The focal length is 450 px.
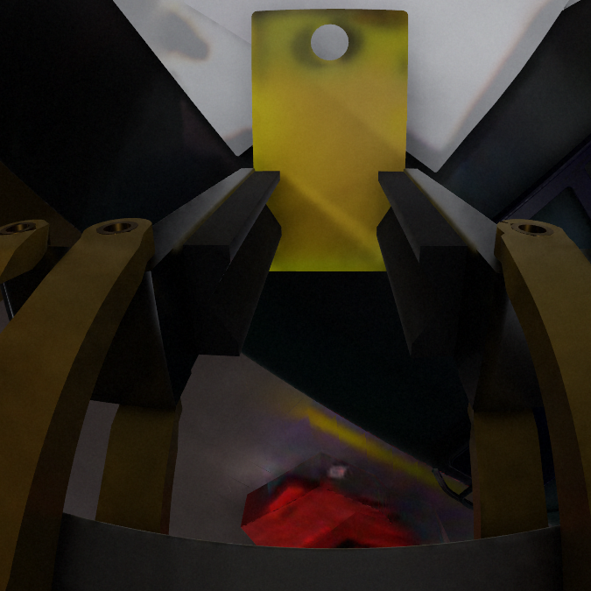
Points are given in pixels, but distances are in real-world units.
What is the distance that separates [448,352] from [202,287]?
42 mm

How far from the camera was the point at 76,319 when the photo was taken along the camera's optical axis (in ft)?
0.113

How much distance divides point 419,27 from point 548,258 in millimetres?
130

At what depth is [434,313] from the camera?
7.0 cm

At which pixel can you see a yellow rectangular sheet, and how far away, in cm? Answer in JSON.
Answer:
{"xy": [313, 197], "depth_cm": 13.1}

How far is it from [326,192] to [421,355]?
0.233 feet

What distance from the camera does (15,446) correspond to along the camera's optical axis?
0.82 inches

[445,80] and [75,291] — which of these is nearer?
[75,291]

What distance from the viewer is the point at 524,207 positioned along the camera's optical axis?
15.9 centimetres

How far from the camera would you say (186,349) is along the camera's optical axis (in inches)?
2.80

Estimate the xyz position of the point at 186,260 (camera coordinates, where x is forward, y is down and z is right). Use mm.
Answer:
(69, -5, -17)

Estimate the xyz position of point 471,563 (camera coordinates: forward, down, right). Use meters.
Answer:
(0.019, 0.014, 0.009)

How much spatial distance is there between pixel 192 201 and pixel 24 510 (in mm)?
80

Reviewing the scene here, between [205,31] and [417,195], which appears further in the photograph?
[205,31]

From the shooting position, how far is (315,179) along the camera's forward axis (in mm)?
129

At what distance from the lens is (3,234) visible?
57mm

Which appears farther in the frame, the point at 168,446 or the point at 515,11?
the point at 515,11

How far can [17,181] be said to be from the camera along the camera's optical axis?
523 millimetres
